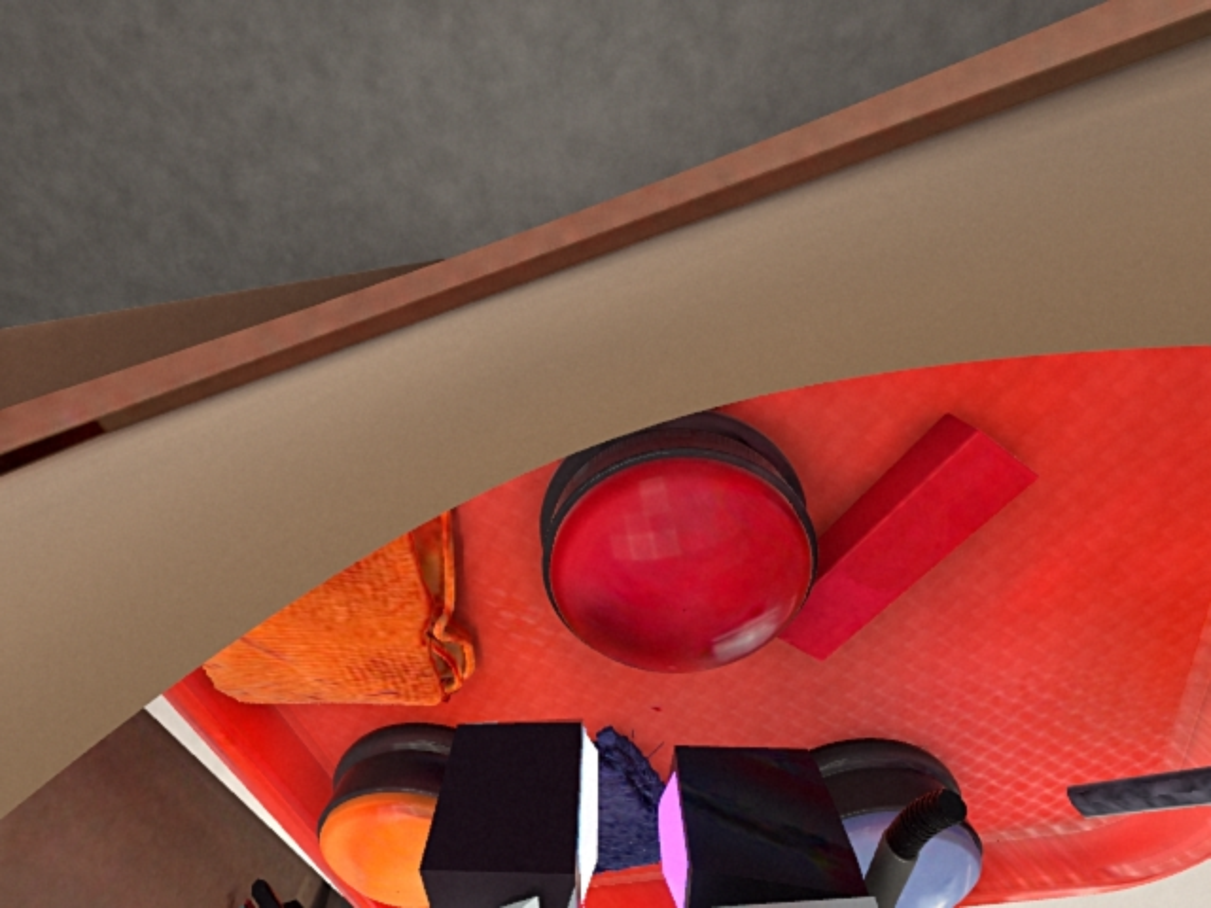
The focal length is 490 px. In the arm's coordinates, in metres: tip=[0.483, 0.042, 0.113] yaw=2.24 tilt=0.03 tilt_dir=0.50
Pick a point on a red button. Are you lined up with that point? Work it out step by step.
Red button: at (655, 528)
Where the gripper would land: (623, 643)
Gap right in the picture ≈ 0.007 m
Gap up in the picture ≈ 0.036 m
Picture right, in the arm's axes = (cos(yaw), sin(yaw)) = (cos(2.24), sin(2.24)) = (-0.620, 0.784)
Picture up, in the arm's axes = (-sin(yaw), cos(yaw)) = (-0.784, -0.620)
Move = gap right × picture right + gap up × picture up = 0.007 × (-0.620, 0.784) + 0.036 × (-0.784, -0.620) = (-0.033, -0.017) m
Goal = tip + move = (0.483, 0.042) + (-0.033, -0.017) = (0.450, 0.025) m
Distance to move = √((-0.033)² + (-0.017)²) = 0.037 m
Lined up (within 0.02 m)? 0.037 ≥ 0.02, so no
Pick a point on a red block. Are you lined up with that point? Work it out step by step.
Red block: at (941, 490)
Where the gripper would land: (623, 643)
Gap right in the picture ≈ 0.087 m
Gap up in the picture ≈ 0.037 m
Picture right, in the arm's axes = (cos(yaw), sin(yaw)) = (cos(2.24), sin(2.24)) = (-0.620, 0.784)
Picture up, in the arm's axes = (-sin(yaw), cos(yaw)) = (-0.784, -0.620)
Move = gap right × picture right + gap up × picture up = 0.087 × (-0.620, 0.784) + 0.037 × (-0.784, -0.620) = (-0.083, 0.045) m
Goal = tip + move = (0.483, 0.042) + (-0.083, 0.045) = (0.400, 0.087) m
Distance to move = √((-0.083)² + 0.045²) = 0.094 m
Lined up (within 0.02 m)? 0.094 ≥ 0.02, so no
